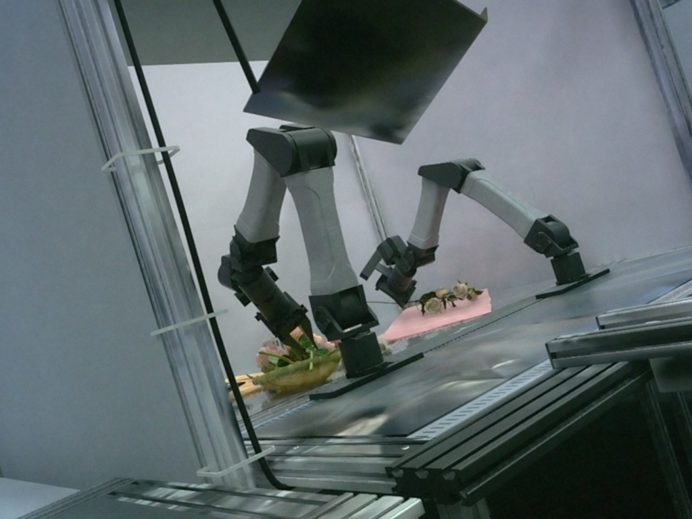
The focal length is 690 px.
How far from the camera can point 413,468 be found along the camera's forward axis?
22.31 inches

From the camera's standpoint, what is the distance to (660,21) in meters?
1.559

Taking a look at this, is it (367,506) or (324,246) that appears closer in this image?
(367,506)

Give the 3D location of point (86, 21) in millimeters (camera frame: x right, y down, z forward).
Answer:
(-272, -250, 725)

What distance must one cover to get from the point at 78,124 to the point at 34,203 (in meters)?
0.227

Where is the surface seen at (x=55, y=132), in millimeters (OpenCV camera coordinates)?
(-352, -154, 838)

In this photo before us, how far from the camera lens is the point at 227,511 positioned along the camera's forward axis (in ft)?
2.071

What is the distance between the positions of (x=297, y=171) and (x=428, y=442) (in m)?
0.552

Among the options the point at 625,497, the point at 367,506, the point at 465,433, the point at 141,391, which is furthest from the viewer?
the point at 625,497

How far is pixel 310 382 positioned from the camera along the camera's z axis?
1.212 meters

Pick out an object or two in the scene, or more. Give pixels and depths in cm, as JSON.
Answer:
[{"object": "yellow woven bamboo scoop", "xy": [277, 379], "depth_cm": 120.3}]

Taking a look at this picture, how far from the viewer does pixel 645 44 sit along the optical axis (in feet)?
5.234

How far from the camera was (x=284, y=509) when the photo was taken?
1.854 ft

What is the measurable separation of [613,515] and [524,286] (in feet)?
2.673

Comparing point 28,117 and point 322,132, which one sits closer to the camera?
point 28,117

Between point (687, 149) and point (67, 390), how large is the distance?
1384mm

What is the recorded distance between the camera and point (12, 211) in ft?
3.405

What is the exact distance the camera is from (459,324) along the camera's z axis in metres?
1.462
